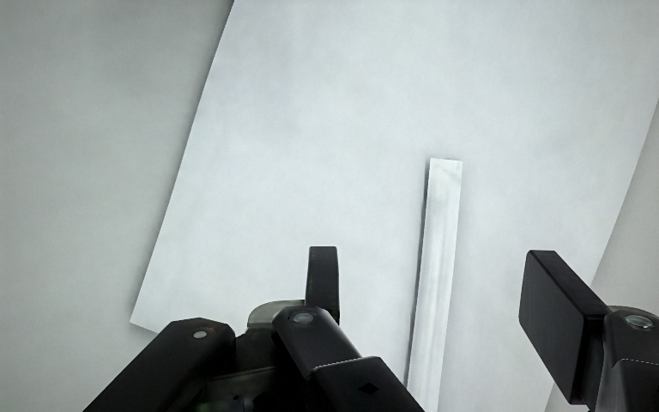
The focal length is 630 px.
A straight line from the spot at [439, 20] to the white wrapped stick at [424, 383] would be 15.4cm long.
A straight line from the spot at [253, 363] to the spot at [452, 130] would be 18.0cm long.
A straight line from the spot at [599, 97] to the spot at [578, 179] would be 3.6cm long.
A straight line from the spot at [177, 402] to the spot at [390, 270] would be 18.1cm long.
